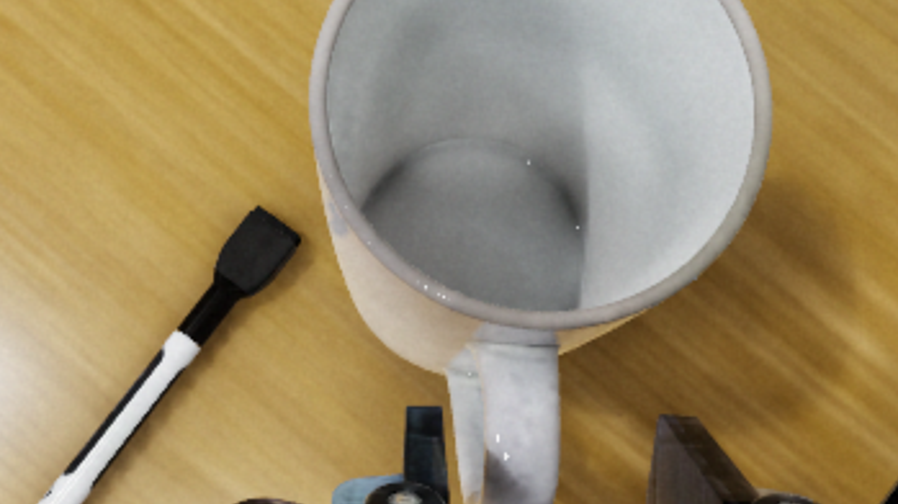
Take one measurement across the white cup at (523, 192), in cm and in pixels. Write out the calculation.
True size ≈ 8.1 cm
Edges: (314, 54), (673, 292)
Apparent size = √((673 - 314)² + (292 - 54)²) = 431 px
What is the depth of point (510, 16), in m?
0.21
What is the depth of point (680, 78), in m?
0.19
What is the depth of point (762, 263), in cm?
28.5
